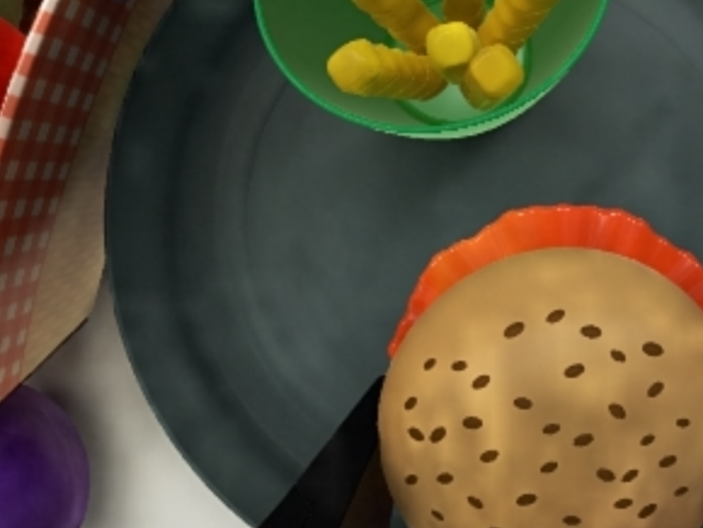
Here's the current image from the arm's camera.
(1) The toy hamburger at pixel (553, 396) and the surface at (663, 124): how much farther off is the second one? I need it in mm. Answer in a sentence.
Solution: From the camera, the surface at (663, 124) is more distant than the toy hamburger at pixel (553, 396) by 98 mm.
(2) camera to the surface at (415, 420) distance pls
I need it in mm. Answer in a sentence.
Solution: In this image, the depth of the surface at (415, 420) is roughly 103 mm.
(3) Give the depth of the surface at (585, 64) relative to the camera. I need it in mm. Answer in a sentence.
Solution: The camera is separated from the surface at (585, 64) by 194 mm.
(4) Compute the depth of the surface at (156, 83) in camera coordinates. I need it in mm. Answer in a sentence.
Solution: The photo places the surface at (156, 83) at a depth of 207 mm.
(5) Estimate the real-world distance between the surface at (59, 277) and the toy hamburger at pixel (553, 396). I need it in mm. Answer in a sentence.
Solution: As the crow flies, the surface at (59, 277) to the toy hamburger at pixel (553, 396) is 174 mm.
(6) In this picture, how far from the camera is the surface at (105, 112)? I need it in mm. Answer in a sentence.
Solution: Seen from the camera, the surface at (105, 112) lies at a depth of 194 mm.
